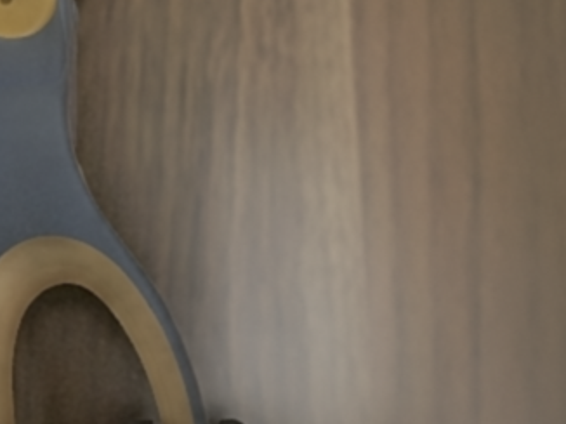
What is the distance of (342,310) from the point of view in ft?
0.423

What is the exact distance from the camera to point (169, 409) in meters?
0.106

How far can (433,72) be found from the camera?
0.140 m

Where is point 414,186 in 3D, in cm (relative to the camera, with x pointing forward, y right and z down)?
(13.5, 2.1, -0.5)

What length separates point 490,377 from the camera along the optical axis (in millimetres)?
130

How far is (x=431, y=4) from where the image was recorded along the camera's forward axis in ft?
0.468

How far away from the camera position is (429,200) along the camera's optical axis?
13.5cm

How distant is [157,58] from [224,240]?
0.035 metres

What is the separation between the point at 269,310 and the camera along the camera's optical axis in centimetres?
12.7

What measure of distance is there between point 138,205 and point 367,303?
0.134ft

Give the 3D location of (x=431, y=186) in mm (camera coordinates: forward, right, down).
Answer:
(135, 24, -5)

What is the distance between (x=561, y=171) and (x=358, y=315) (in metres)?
0.043

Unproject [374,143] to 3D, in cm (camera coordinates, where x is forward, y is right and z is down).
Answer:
(13.6, 1.5, -1.2)

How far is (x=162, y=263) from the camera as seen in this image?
0.127 meters

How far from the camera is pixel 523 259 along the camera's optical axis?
0.442 feet
